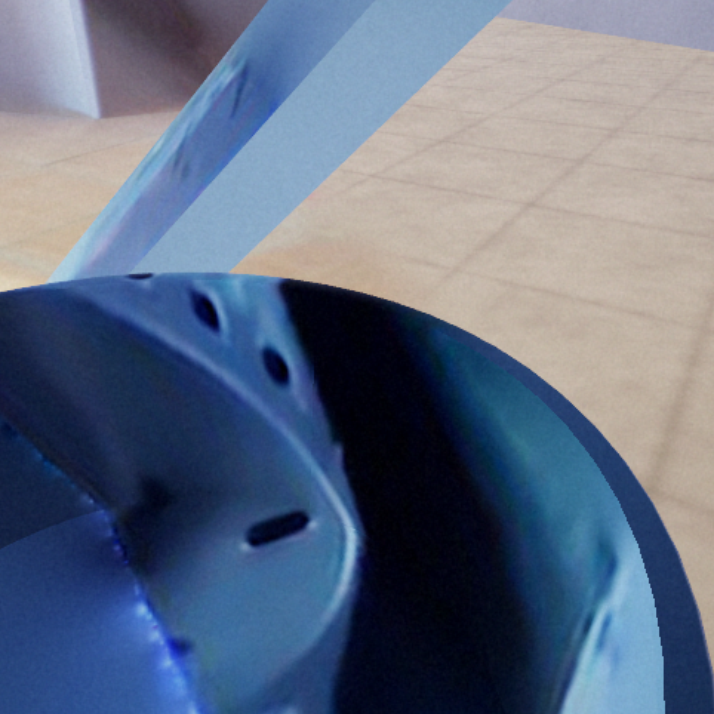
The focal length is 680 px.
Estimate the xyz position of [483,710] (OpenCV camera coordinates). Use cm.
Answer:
(4.5, 12.6, 24.3)

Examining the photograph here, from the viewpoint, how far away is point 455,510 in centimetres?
26.6

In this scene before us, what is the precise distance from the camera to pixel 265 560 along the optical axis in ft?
0.988

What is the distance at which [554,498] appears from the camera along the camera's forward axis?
209 millimetres

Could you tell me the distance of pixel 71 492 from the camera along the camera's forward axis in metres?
0.318

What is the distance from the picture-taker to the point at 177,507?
329mm

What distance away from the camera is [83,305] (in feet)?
0.946

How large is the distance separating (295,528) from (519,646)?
12.1cm

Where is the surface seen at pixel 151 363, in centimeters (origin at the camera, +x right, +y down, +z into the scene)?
(-9.2, 0.3, 30.6)

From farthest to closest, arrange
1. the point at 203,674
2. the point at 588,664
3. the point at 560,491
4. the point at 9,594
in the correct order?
the point at 9,594
the point at 203,674
the point at 560,491
the point at 588,664

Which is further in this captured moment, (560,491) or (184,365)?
(184,365)

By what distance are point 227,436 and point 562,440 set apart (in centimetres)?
17.0

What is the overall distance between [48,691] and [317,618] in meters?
0.102

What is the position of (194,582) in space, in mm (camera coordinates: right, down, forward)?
(-69, 96, 291)

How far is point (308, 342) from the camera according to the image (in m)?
0.292

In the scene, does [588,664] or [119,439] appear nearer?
[588,664]

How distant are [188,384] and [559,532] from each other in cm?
17.8

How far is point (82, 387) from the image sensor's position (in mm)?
302

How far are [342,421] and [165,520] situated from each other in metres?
0.100

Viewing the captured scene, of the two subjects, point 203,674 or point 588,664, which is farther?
point 203,674

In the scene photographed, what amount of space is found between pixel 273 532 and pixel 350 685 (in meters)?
0.084

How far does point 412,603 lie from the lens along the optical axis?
0.925ft

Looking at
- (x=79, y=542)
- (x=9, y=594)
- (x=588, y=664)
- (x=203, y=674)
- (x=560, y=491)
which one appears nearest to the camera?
(x=588, y=664)
